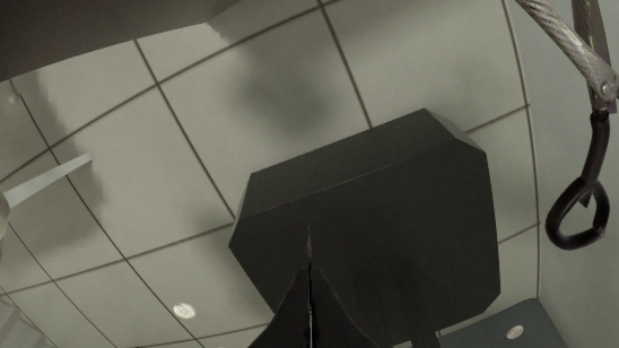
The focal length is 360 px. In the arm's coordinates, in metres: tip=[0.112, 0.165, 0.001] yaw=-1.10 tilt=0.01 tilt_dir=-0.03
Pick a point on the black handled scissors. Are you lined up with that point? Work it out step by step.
Black handled scissors: at (609, 85)
Where the gripper would land: (308, 219)
Error right in the image ~ 0.123 m
Error up in the image ~ 0.057 m
Image right, in the arm's axes = (cos(yaw), sin(yaw)) = (cos(-1.10), sin(-1.10)) = (0.454, -0.891)
Image up, in the arm's axes = (-sin(yaw), cos(yaw)) = (0.891, 0.454)
Move = error right * image right + error up * image up = 0.123 * (0.454, -0.891) + 0.057 * (0.891, 0.454) = (0.107, -0.084) m
New position = tip + move = (0.112, 0.165) + (0.107, -0.084) = (0.219, 0.081) m
Length of the move = sqrt(0.107**2 + (-0.084)**2) = 0.136 m
Lined up (within 0.02 m)? 0.136 >= 0.02, so no
